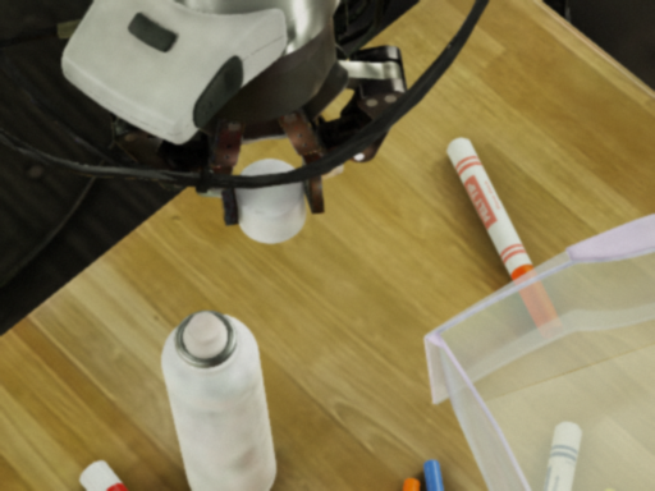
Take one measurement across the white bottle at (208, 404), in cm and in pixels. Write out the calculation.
Real size ≈ 4.8 cm
Opposite edges: (171, 410), (264, 396)
Size in the image = √((264 - 171)² + (410 - 396)²) = 94 px
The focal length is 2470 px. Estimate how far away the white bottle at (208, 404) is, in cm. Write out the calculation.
Depth = focal length × real size / size in the image = 2470 × 4.8 / 94 = 126.1 cm
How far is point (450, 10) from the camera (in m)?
1.510
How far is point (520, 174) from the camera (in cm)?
144.8
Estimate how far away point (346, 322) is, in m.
1.405
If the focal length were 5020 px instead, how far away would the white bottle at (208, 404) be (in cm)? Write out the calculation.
Depth = focal length × real size / size in the image = 5020 × 4.8 / 94 = 256.3 cm
